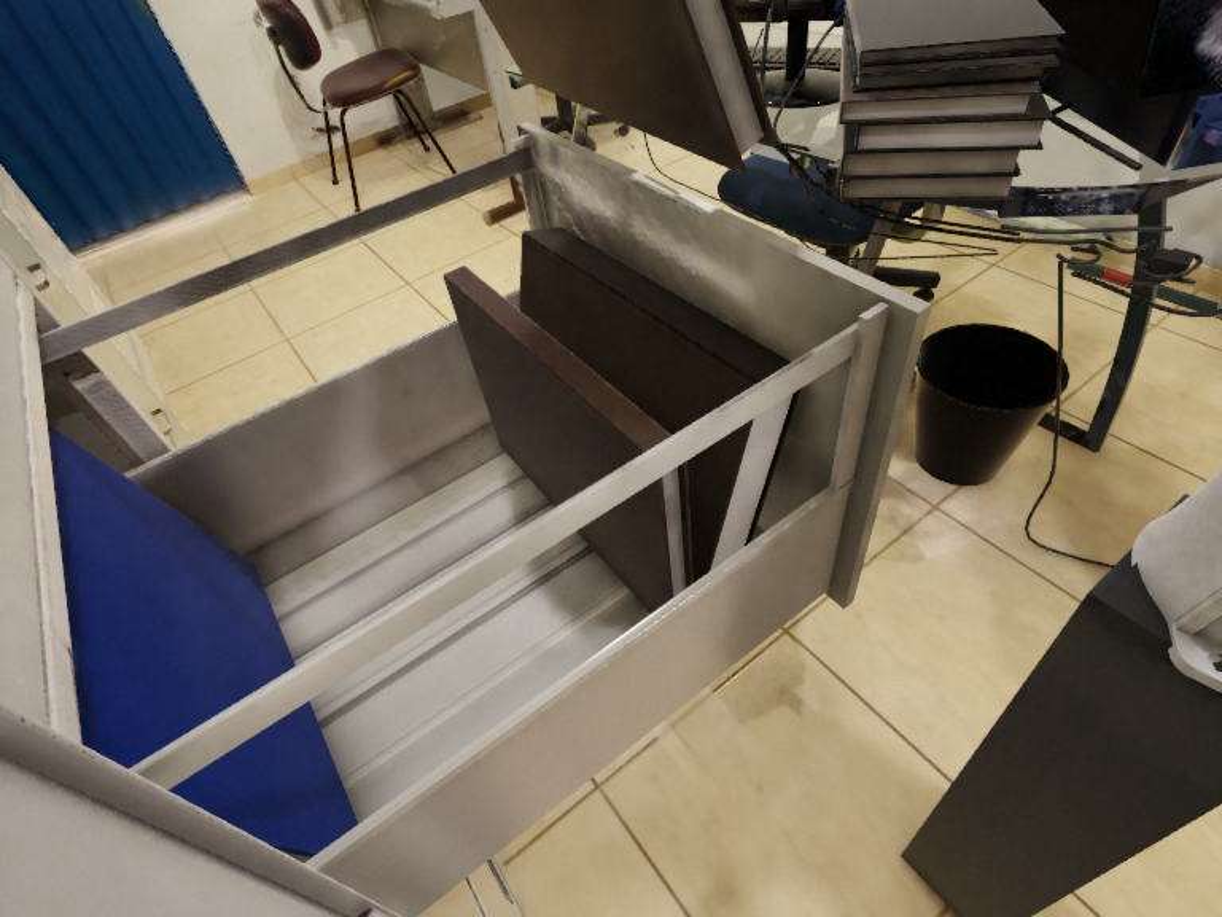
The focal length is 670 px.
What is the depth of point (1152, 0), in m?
0.761
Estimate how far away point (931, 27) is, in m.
0.799
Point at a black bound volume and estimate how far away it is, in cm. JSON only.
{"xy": [937, 67], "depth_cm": 78.2}
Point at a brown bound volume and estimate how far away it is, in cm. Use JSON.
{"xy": [551, 419], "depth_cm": 52.9}
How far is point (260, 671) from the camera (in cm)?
50.6
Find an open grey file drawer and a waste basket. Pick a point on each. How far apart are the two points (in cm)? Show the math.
Open grey file drawer: pixel (490, 677), depth ≈ 54.7 cm
Waste basket: pixel (955, 386), depth ≈ 154.7 cm
Difference across the image ≈ 96.1 cm
Depth difference = 154.7 - 54.7 = 100.0 cm
Total distance = sqrt(difference across the image^2 + depth difference^2) = sqrt(96.1^2 + 100.0^2) = 138.7 cm
